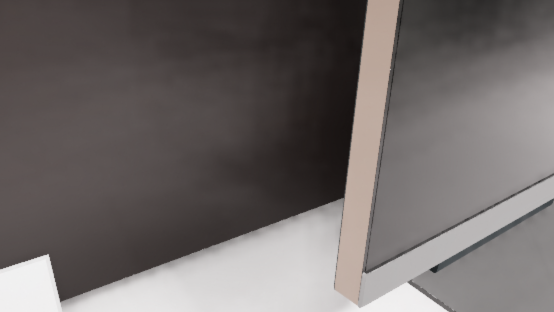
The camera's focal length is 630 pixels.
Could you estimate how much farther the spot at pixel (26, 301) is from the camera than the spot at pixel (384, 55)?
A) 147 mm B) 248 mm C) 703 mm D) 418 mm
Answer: A)
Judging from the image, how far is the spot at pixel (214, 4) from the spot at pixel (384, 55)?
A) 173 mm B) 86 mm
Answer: A)
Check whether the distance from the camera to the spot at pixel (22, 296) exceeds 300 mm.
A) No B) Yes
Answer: B)
